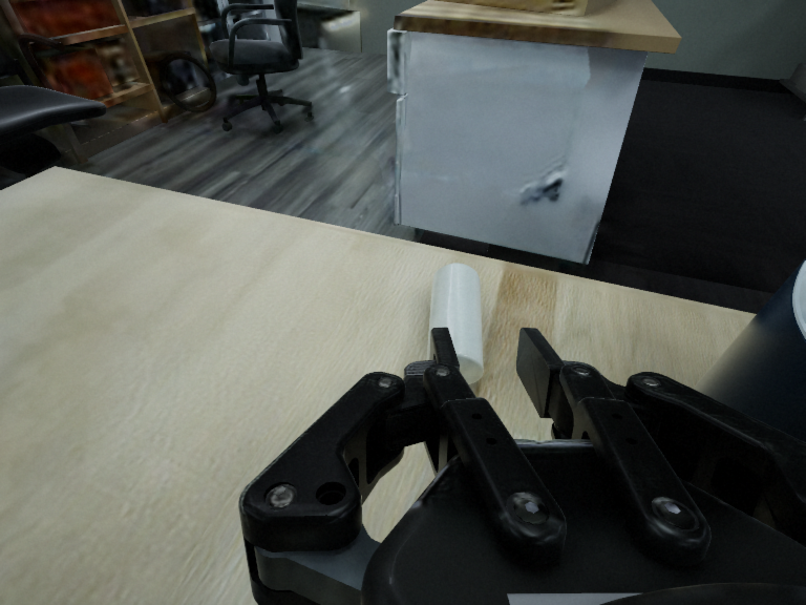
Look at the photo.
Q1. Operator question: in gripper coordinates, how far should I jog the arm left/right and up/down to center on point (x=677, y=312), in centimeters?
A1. 16.5 centimeters to the right and 2.7 centimeters down.

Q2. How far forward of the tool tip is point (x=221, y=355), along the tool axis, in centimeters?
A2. 6.9 centimeters.

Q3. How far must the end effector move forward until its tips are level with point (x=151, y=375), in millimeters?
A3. 55 millimeters.

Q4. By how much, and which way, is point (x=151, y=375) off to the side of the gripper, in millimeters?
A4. 184 millimeters to the left.

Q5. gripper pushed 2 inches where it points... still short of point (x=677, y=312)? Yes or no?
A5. Yes.

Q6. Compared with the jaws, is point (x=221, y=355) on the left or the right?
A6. Left.

